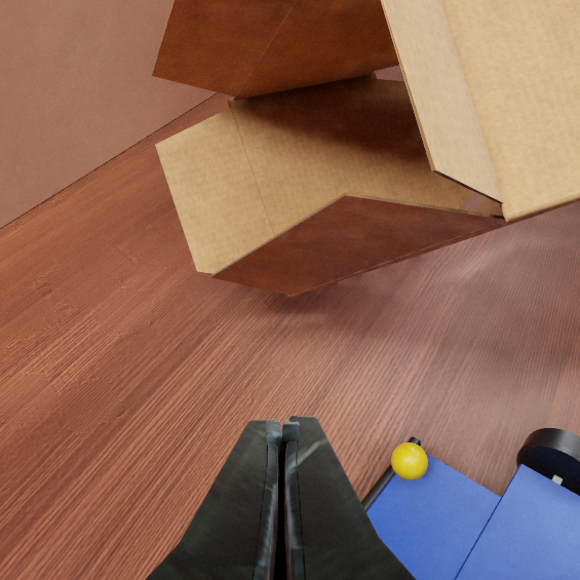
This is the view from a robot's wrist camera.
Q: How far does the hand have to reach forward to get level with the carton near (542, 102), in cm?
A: 17.6
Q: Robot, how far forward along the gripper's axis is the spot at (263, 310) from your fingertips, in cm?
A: 37.1
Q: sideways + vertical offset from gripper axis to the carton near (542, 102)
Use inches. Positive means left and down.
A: [-3.9, -0.4]
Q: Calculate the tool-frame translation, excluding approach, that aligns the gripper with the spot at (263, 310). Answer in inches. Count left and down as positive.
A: [0.6, 8.0]
